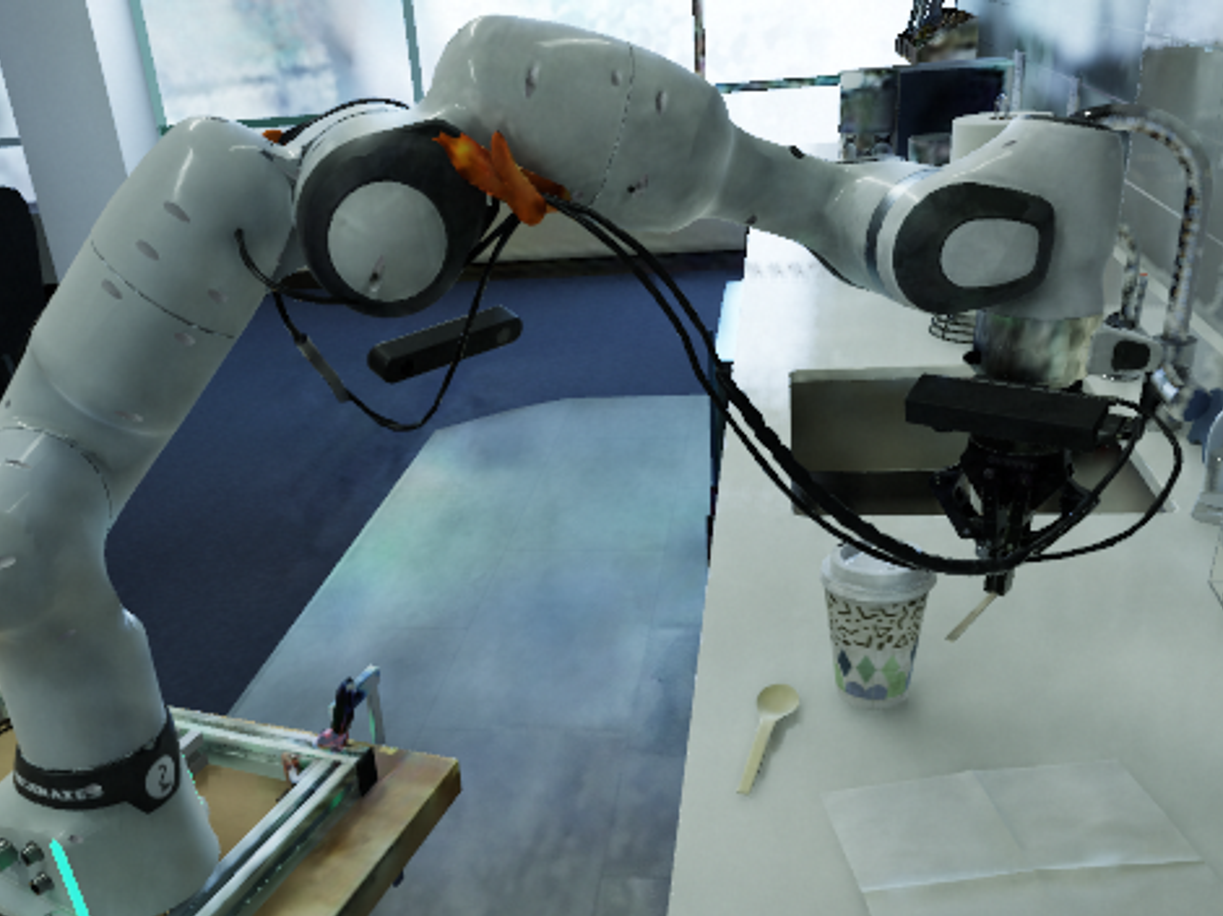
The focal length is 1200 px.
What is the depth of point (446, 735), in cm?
259.8
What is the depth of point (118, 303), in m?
0.74
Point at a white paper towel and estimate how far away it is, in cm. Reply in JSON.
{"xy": [1068, 912], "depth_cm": 77.1}
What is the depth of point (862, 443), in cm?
187.9
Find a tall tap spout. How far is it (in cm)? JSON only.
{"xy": [1195, 196], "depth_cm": 136.8}
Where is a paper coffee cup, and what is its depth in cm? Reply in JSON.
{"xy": [862, 675], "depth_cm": 98.4}
